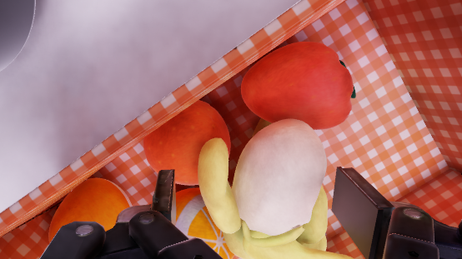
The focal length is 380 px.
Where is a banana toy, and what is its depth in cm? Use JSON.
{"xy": [284, 221], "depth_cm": 17.5}
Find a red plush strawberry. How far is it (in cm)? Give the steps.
Pixel: (324, 80)
Opposite edges: (245, 74), (355, 92)
Span in pixels = sqrt((355 - 245)^2 + (92 - 74)^2) = 111 px
Physical span ≈ 5.2 cm
Distance from the camera = focal length * physical span / span in pixels = 380 * 5.2 / 111 = 17.8 cm
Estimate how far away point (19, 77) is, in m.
0.227
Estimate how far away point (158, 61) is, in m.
0.224
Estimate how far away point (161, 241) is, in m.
0.105
